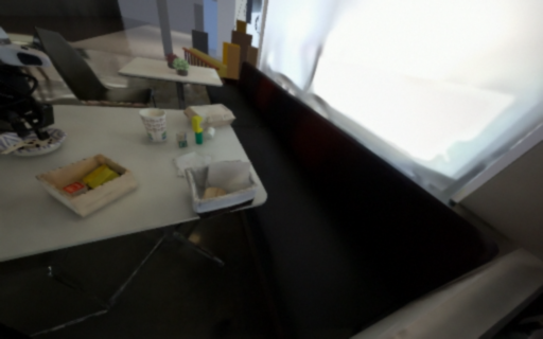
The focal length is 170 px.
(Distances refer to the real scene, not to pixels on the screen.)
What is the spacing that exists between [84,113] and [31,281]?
0.870 meters

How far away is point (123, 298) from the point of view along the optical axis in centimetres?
84.6

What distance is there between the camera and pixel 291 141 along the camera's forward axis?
4.397 ft

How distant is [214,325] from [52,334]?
0.662m

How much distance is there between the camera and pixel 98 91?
1498 mm

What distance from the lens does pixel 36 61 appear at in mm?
381

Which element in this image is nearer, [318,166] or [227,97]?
[318,166]

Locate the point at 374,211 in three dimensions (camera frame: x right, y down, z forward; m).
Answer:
(0.474, 0.192, 0.774)

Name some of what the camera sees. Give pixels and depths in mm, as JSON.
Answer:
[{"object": "basket", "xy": [223, 203], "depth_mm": 451}, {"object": "wooden box", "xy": [92, 200], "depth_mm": 413}, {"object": "patterned paper cup", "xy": [147, 114], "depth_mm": 678}]

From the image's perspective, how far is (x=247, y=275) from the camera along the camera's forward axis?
40.79 inches

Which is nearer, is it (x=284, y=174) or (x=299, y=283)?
(x=299, y=283)

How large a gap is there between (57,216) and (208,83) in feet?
4.590

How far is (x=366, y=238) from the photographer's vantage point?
80.5 centimetres

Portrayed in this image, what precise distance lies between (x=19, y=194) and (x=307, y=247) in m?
0.902

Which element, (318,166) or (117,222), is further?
(318,166)

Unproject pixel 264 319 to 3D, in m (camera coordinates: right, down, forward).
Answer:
(-0.036, 0.792, 0.892)

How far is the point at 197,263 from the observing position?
1035mm

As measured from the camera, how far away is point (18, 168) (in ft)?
1.559
